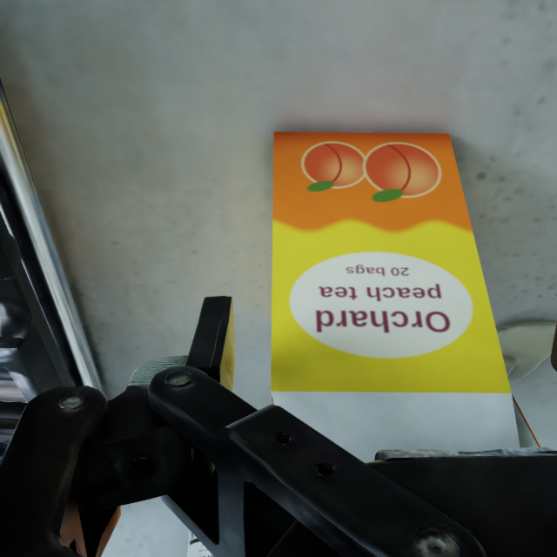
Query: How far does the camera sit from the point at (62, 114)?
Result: 8.6 inches
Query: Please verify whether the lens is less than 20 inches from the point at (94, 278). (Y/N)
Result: Y
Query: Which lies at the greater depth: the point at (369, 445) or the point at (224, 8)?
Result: The point at (224, 8)
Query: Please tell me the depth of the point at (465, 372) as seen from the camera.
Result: 6.5 inches
